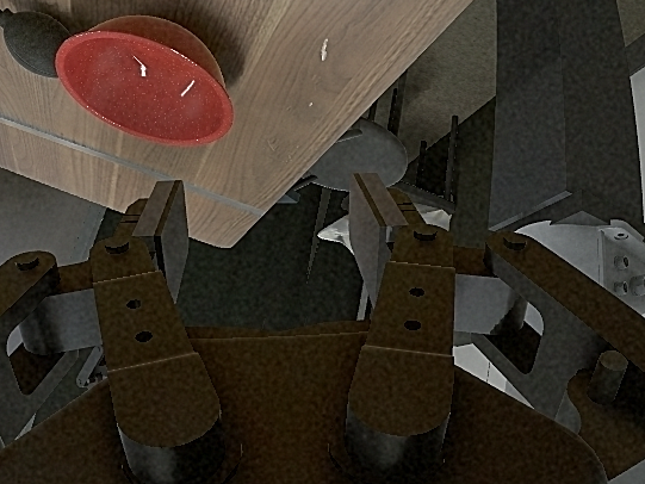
farther of the black air blower at column 28, row 29 and the red bowl at column 142, row 55	the red bowl
camera range to point column 265, row 163	63.7 cm
estimated depth of point column 118, row 172	75.0 cm
